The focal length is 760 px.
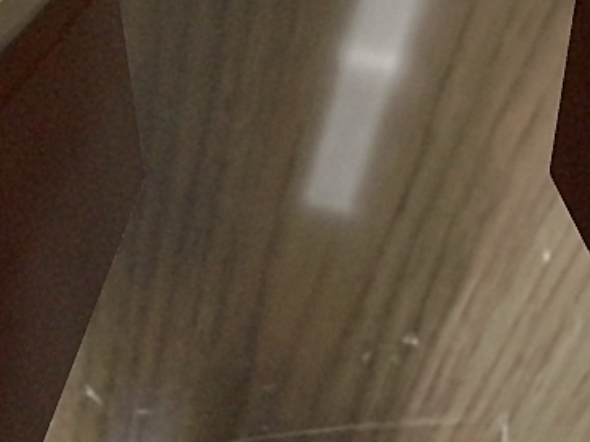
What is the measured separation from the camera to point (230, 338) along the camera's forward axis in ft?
0.547

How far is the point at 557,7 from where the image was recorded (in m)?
0.123

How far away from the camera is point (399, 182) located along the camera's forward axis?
5.63 inches

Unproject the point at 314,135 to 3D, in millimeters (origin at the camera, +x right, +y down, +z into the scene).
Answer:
(3, -16, 138)

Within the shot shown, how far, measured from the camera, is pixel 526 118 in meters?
0.135

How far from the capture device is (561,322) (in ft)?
0.530

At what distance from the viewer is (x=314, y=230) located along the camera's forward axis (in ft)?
0.492

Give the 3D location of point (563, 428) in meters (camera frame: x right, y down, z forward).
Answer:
(0.061, 0.046, 0.180)

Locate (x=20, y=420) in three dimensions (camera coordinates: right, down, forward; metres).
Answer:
(-0.018, 0.013, 0.050)

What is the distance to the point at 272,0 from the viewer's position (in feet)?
0.404

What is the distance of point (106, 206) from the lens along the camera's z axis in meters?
0.068

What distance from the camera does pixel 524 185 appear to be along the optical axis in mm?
143
